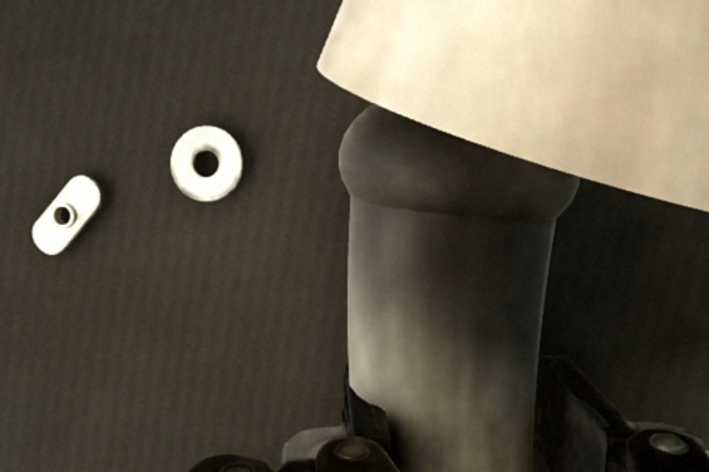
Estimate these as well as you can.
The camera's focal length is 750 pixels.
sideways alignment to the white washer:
Left 2.3 in
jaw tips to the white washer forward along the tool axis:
1.5 in
